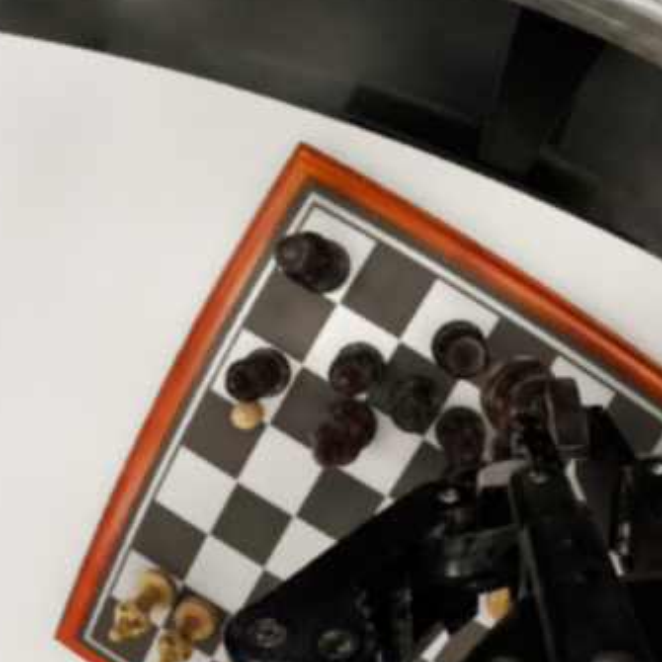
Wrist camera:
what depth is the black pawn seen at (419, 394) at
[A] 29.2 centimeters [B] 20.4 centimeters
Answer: [A] 29.2 centimeters
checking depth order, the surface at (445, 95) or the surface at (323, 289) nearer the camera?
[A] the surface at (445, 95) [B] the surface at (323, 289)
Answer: [B] the surface at (323, 289)
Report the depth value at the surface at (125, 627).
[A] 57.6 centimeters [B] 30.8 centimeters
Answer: [B] 30.8 centimeters
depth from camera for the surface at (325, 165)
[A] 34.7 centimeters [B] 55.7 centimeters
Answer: [A] 34.7 centimeters
